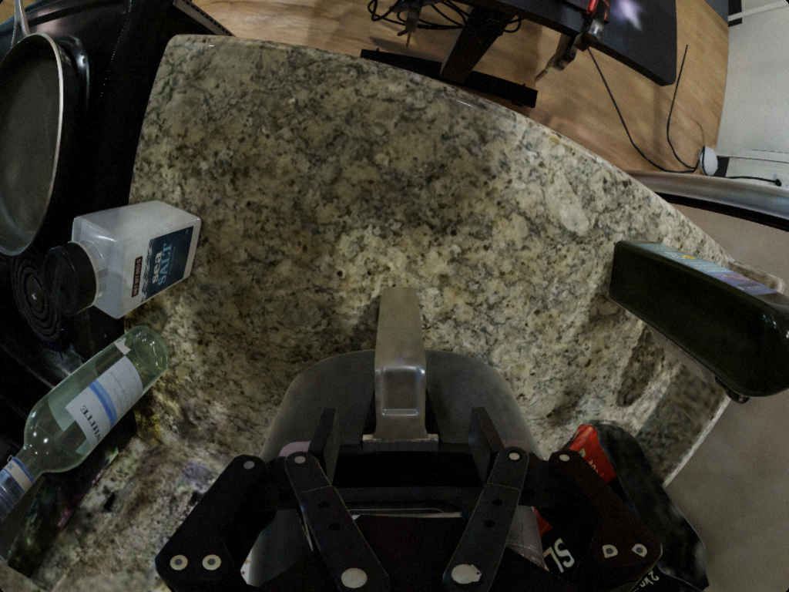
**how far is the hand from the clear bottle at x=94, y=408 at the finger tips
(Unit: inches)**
Estimated at 12.3in.

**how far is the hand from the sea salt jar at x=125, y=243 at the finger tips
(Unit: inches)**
Estimated at 9.3in.

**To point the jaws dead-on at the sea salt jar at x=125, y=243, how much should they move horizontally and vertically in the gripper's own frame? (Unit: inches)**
Go 8.3in left and 3.6in up.

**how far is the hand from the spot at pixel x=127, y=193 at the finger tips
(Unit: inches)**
Estimated at 15.9in.

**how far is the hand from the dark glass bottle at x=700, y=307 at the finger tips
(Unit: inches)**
Estimated at 9.8in.

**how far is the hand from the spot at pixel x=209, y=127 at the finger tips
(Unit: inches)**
Estimated at 13.0in.

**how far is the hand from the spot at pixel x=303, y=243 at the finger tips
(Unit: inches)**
Estimated at 8.8in.

